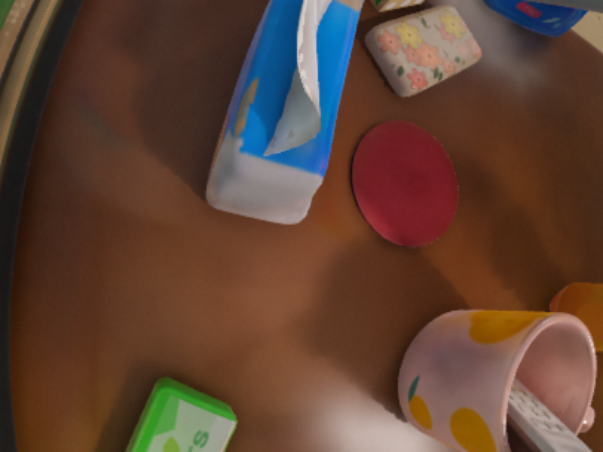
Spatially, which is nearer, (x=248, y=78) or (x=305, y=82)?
(x=305, y=82)

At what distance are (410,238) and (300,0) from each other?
0.169 metres

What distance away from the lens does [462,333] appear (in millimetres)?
216

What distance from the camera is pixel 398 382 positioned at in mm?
243

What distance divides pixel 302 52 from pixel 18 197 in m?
0.168

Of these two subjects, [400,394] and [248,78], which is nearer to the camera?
[248,78]

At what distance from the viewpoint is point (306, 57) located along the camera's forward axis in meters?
0.118

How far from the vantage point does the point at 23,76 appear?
0.534 ft

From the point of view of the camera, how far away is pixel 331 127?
0.529ft

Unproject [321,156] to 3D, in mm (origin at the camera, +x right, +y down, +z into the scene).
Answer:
(8, -28, 161)

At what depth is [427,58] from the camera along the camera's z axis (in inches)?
10.70

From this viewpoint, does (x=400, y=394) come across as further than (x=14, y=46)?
Yes

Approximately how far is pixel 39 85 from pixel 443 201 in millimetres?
276

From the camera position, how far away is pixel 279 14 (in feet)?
0.528

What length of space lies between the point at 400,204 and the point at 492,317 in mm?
98

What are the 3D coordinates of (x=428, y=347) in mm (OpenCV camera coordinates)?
(77, 77, 232)

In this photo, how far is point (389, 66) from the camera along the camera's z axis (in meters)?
0.266
